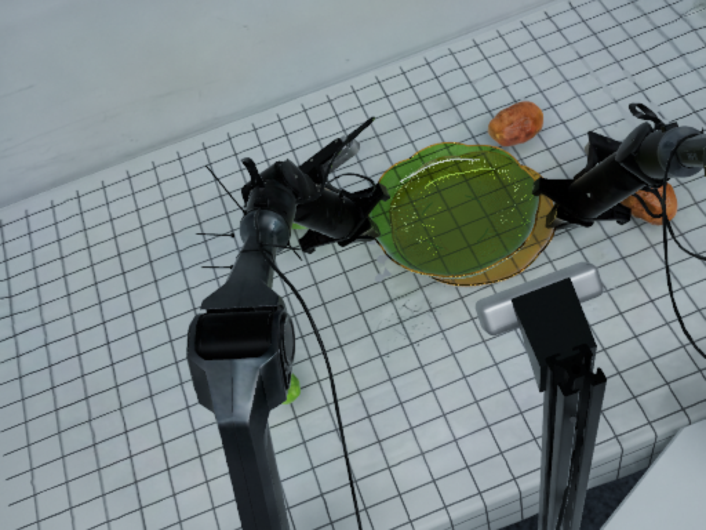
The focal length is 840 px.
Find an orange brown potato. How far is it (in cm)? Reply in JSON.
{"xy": [505, 133], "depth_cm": 132.1}
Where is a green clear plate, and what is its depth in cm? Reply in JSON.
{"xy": [470, 210], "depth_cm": 123.7}
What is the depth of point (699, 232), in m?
1.22
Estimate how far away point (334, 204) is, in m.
1.08
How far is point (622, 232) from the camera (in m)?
1.24
